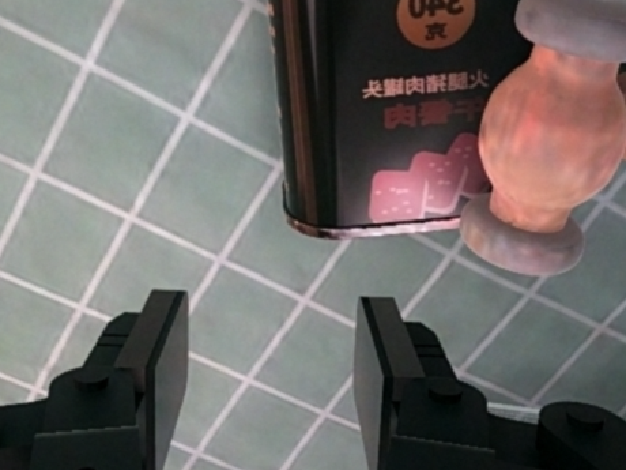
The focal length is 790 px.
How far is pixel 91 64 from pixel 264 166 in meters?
0.073

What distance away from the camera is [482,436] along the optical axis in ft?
0.351

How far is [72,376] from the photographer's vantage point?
0.117 metres

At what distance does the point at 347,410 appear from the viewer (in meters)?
0.358

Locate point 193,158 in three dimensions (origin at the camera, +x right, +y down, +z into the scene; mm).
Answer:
(-45, -29, 292)

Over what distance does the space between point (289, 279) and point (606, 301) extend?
13.2cm

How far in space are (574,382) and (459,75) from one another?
186 millimetres

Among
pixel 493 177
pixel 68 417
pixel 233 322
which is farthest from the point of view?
pixel 233 322

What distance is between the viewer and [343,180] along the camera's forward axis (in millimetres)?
242

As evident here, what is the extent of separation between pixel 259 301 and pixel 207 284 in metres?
0.023

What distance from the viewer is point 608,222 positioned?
1.037ft

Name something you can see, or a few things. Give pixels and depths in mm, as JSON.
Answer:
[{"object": "wooden toy hammer", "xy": [561, 160], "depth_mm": 201}]

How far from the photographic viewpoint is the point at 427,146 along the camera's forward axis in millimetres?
238

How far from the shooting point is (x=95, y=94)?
277 mm

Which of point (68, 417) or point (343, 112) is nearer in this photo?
point (68, 417)

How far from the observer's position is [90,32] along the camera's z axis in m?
0.265

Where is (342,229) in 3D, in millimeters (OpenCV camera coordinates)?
(9, -2, 249)
